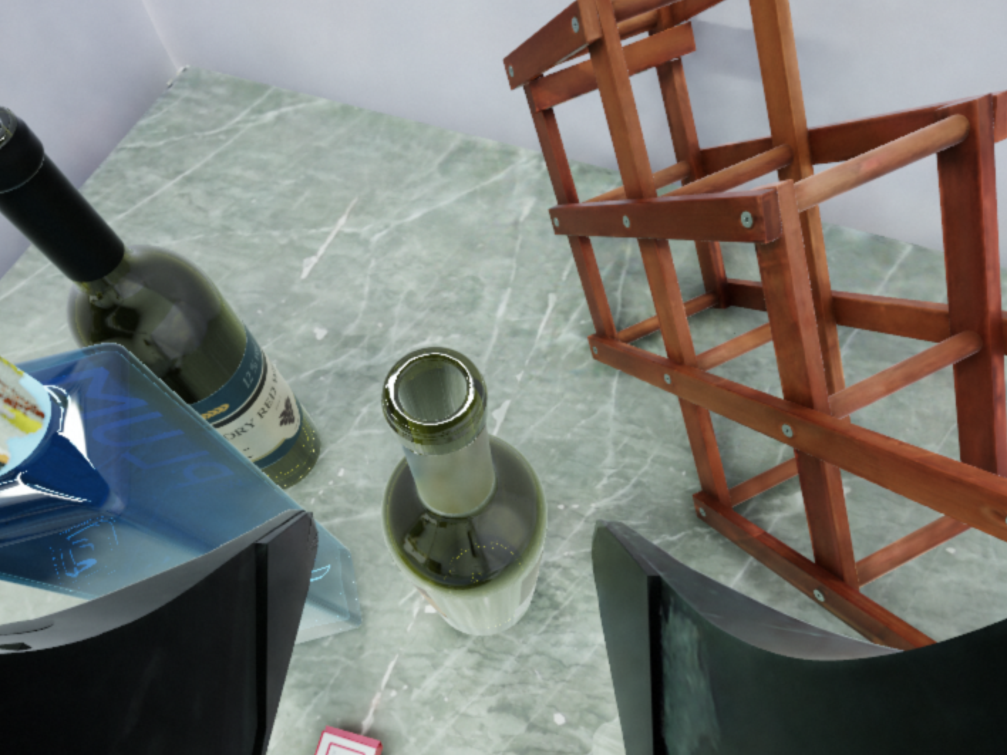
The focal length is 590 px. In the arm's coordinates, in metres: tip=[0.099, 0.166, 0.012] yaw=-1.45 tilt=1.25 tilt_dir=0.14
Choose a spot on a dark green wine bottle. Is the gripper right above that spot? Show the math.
Dark green wine bottle: pixel (475, 518)
Going straight down, the gripper lands at: (477, 585)
Gap right in the picture ≈ 0.000 m
Gap up in the picture ≈ 0.020 m
Picture right, in the arm's axes = (cos(yaw), sin(yaw)) = (cos(-1.45), sin(-1.45)) = (0.121, -0.993)
Picture up, in the arm's axes = (-sin(yaw), cos(yaw)) = (0.993, 0.121)
Move = gap right × picture right + gap up × picture up = 0.000 × (0.121, -0.993) + 0.020 × (0.993, 0.121) = (0.020, 0.002) m
Target = tip + move = (0.099, 0.166) + (0.020, 0.002) = (0.119, 0.168) m
Distance to move = √(0.020² + 0.002²) = 0.02010 m
Lined up (within 0.02 m)? 0.02010 ≥ 0.02, so no
